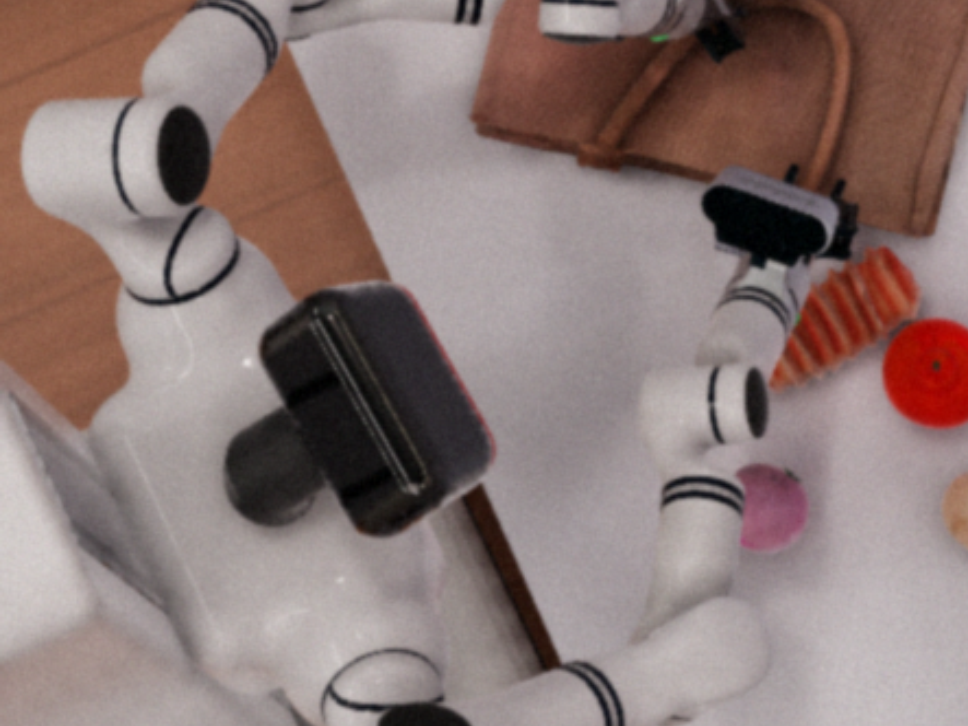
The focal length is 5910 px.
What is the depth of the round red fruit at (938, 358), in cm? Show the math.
Physical size: about 8.3 cm
Opposite edges: (938, 317), (938, 428)
Size in the image = 428 - 317 = 111 px
Depth = focal length * physical size / size in the image = 5910 * 8.3 / 111 = 441.9 cm
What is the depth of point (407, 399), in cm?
388.7
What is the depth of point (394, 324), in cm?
391.7
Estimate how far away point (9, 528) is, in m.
3.521
